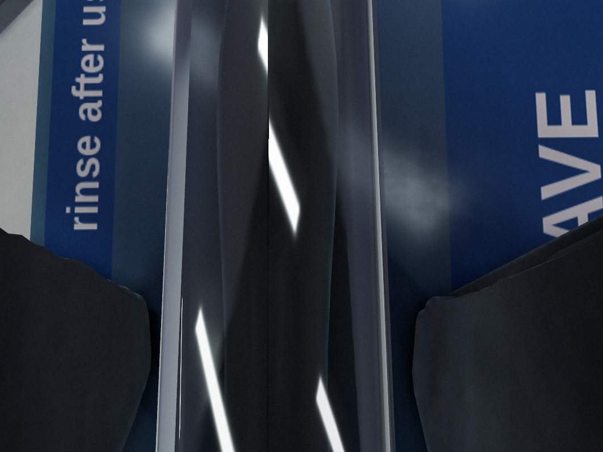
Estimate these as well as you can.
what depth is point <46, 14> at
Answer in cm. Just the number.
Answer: 9.0
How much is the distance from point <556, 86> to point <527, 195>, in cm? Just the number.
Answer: 1.8
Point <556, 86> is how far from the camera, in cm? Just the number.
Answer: 8.6
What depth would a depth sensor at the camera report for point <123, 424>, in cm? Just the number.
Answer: 7.0
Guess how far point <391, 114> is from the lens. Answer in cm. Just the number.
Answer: 8.6
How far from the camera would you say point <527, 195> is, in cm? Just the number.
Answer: 8.4
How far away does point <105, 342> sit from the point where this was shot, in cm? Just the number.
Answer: 6.4
